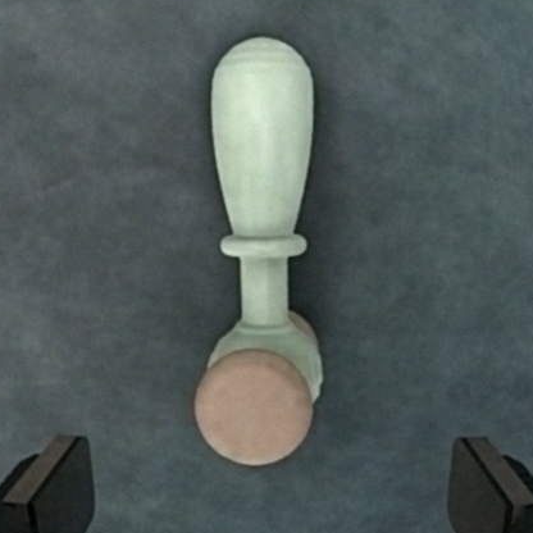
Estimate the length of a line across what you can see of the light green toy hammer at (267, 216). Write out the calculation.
Real size: about 12.4 cm
Endpoints: (254, 465), (277, 39)
Size in pixels = sqrt((277 - 254)^2 + (465 - 39)^2) = 427 px
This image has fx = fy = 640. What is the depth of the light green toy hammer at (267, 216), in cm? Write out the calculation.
Distance from the camera = focal length * real size / size in pixels = 640 * 12.4 / 427 = 18.6 cm
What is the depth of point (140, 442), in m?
0.263
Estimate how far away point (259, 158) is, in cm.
18.5
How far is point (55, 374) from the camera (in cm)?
24.7
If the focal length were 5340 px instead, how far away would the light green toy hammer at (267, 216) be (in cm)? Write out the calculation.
Distance from the camera = focal length * real size / size in pixels = 5340 * 12.4 / 427 = 155.1 cm
